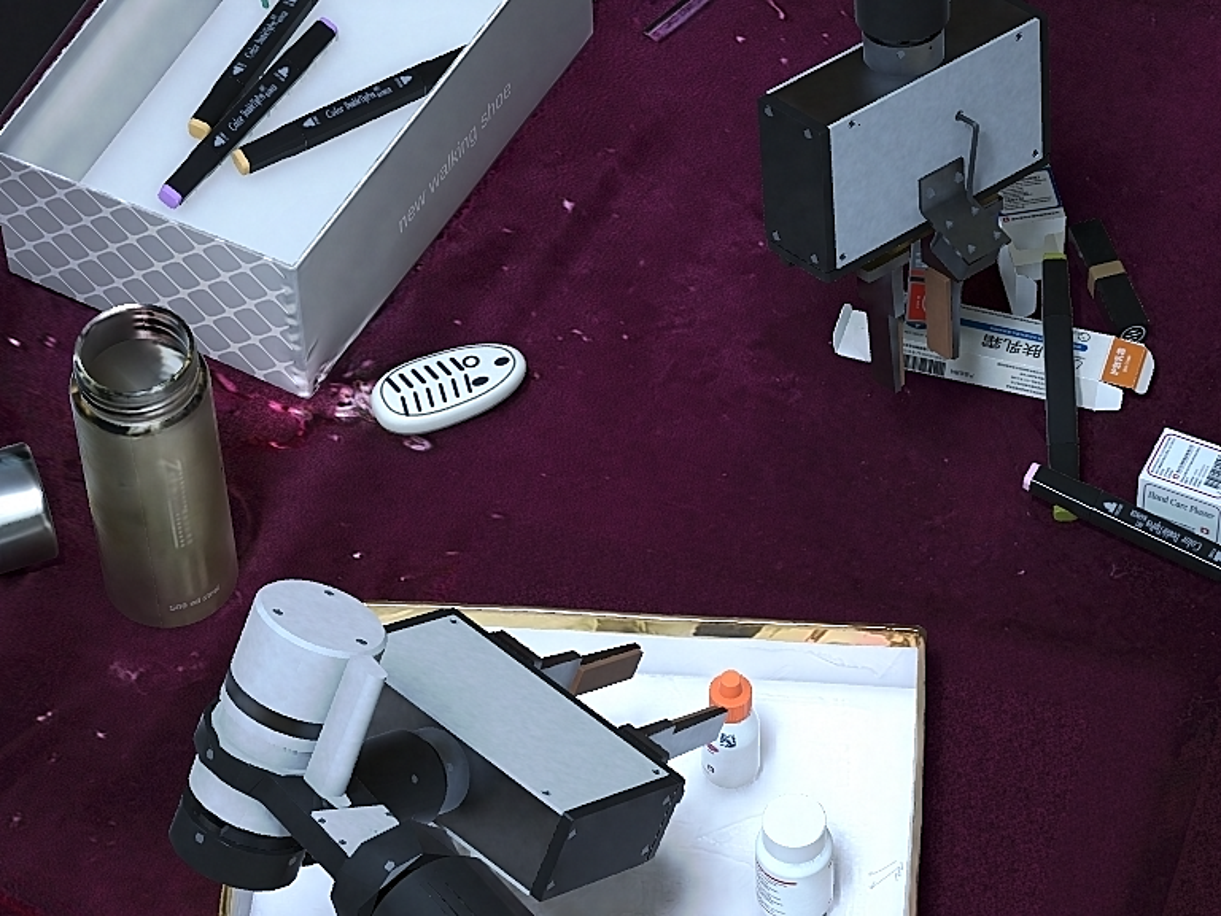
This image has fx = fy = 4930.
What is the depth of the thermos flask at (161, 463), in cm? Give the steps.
Physical size: about 6.6 cm
Endpoints: (84, 477), (220, 453)
Size in pixels = sqrt((220 - 84)^2 + (477 - 453)^2) = 138 px
Depth = focal length * physical size / size in pixels = 4930 * 6.6 / 138 = 235.8 cm
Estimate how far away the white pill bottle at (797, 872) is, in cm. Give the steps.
Physical size: about 3.5 cm
Endpoints: (755, 872), (832, 872)
Size in pixels = 832 - 755 = 77 px
Depth = focal length * physical size / size in pixels = 4930 * 3.5 / 77 = 224.1 cm
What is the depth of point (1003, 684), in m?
2.364
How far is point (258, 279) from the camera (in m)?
2.430
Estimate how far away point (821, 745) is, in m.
2.341
